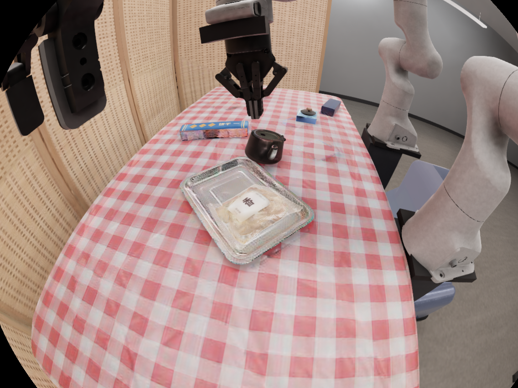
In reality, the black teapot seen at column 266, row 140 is 8.7 cm wide.
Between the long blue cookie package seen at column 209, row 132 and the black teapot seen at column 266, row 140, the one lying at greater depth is the long blue cookie package.
